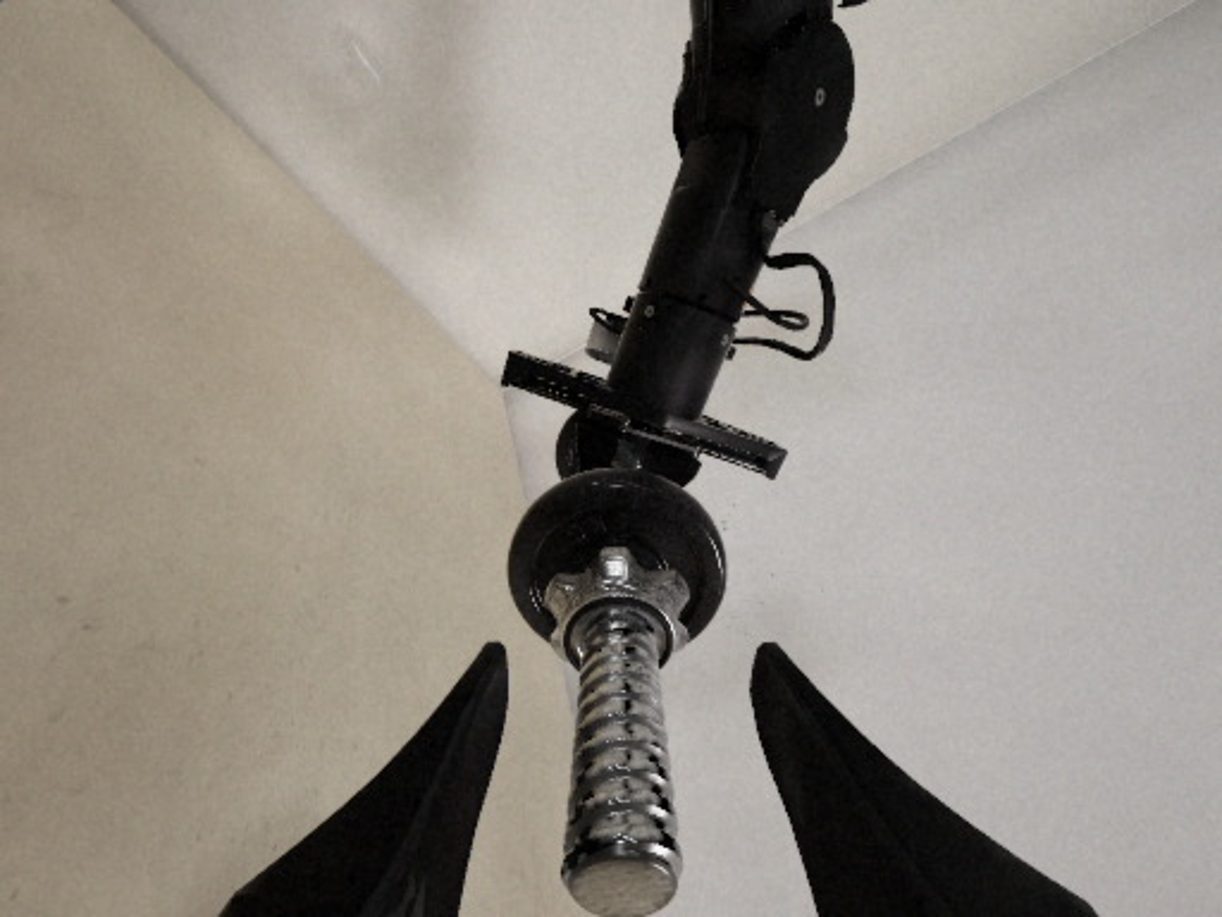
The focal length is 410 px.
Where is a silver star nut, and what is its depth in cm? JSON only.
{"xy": [624, 581], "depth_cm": 13.5}
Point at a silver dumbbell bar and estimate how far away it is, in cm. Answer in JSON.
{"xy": [614, 686], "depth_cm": 10.7}
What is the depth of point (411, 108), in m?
0.558
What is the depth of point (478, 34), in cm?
52.3
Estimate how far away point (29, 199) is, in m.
0.277
